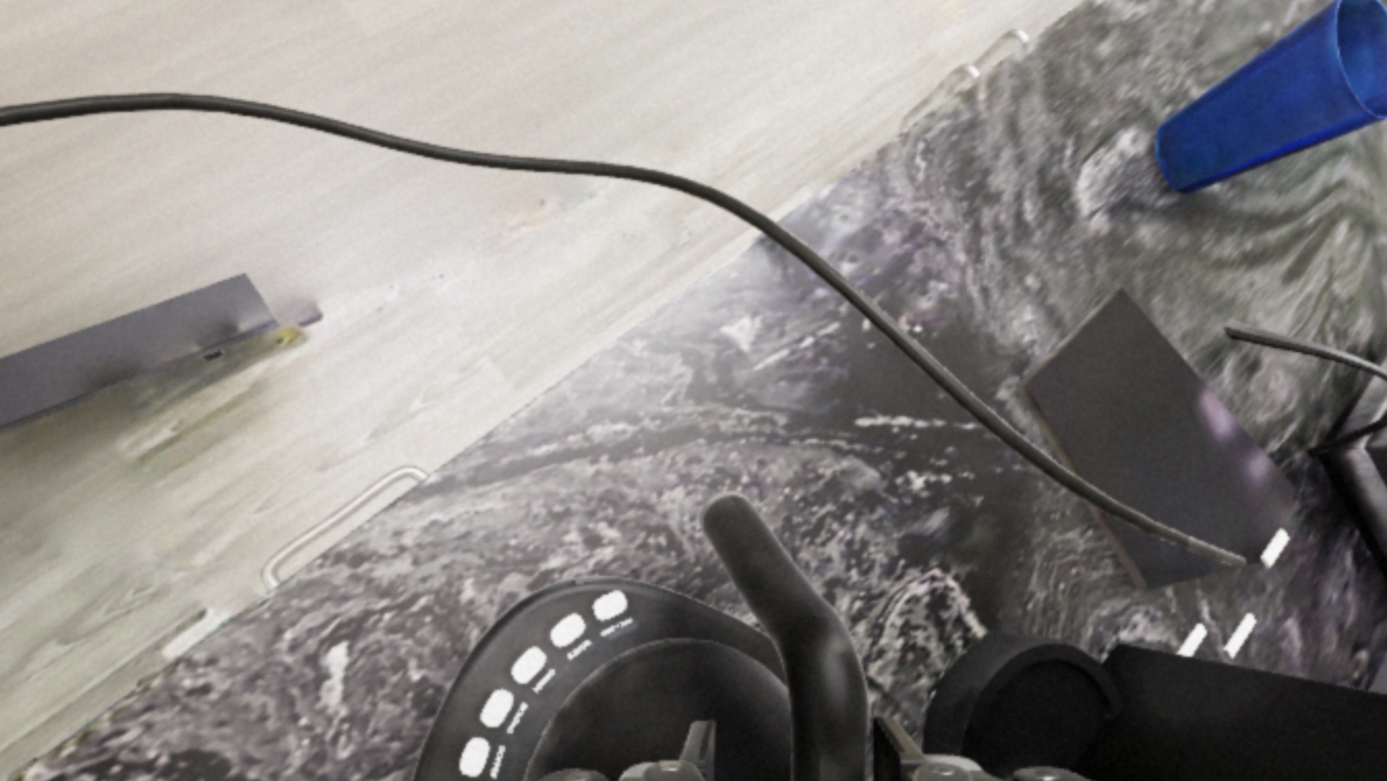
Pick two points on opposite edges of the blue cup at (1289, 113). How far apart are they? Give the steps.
Physical size: about 7.2 cm
Edge pixels: (1250, 58), (1313, 146)
Apparent size = sqrt((1313 - 1250)^2 + (146 - 58)^2) = 108 px
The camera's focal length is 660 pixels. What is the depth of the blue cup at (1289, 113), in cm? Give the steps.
Depth = focal length * physical size / apparent size = 660 * 7.2 / 108 = 44.0 cm
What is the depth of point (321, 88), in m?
1.097
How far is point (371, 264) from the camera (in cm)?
111.0
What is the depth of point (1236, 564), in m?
0.467
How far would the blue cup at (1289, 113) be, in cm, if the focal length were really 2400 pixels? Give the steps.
Depth = focal length * physical size / apparent size = 2400 * 7.2 / 108 = 160.0 cm
